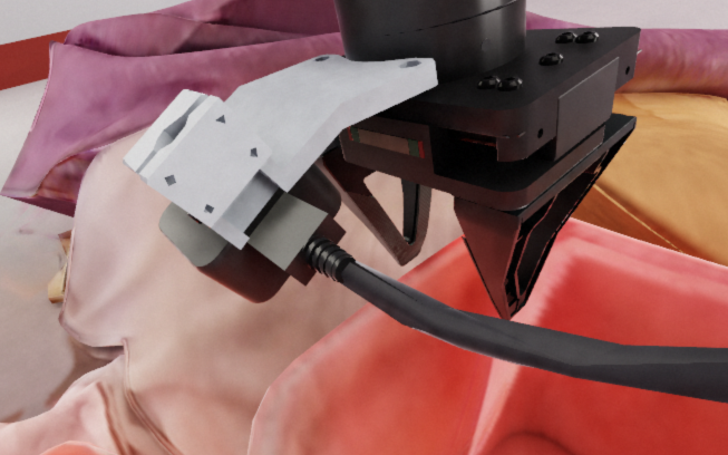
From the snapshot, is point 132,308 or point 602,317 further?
point 132,308

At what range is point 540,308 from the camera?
25.6 centimetres

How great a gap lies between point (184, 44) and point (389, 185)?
23.2 centimetres

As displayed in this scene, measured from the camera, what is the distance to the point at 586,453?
0.28 m

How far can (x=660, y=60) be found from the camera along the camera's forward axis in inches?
13.96

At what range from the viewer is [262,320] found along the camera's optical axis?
0.953ft

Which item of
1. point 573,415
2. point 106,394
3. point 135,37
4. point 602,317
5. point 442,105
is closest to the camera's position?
point 442,105

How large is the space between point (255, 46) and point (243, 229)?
301mm

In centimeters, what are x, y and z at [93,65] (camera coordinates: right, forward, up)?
(-26.9, 40.9, 16.1)

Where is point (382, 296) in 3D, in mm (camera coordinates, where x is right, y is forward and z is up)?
(3, 79, -13)

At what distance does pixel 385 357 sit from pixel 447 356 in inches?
2.03

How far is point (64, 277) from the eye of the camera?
57.6 centimetres

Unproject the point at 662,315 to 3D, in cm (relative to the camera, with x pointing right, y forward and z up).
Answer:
(14.1, 20.6, -4.2)

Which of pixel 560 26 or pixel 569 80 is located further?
pixel 560 26

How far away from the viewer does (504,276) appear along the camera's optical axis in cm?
14.0

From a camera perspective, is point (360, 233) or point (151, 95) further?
point (151, 95)

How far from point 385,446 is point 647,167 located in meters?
0.21

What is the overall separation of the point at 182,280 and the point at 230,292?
46 millimetres

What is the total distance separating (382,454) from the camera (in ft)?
0.72

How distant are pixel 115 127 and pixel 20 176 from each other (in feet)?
0.80

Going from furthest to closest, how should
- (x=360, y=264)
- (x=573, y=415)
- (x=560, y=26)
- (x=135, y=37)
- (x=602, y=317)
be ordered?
(x=560, y=26) > (x=135, y=37) > (x=573, y=415) > (x=602, y=317) > (x=360, y=264)

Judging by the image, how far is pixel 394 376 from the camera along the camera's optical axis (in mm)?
208

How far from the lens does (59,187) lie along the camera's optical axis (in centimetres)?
48.3
